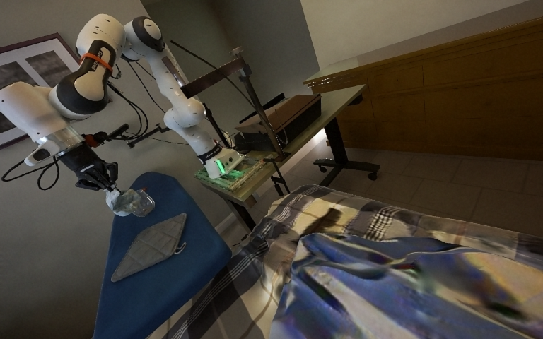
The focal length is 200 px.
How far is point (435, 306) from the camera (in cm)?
33.7
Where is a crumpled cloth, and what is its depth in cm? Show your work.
Position in the image: (120, 203)
Endpoints: (123, 190), (123, 215)
Apparent span = 215 - 190 = 25 px
True span ~ 8.7 cm
Distance = focal length * true span / apparent span = 200 * 8.7 / 25 = 69.6 cm
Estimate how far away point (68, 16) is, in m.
1.199
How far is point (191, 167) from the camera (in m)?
1.766
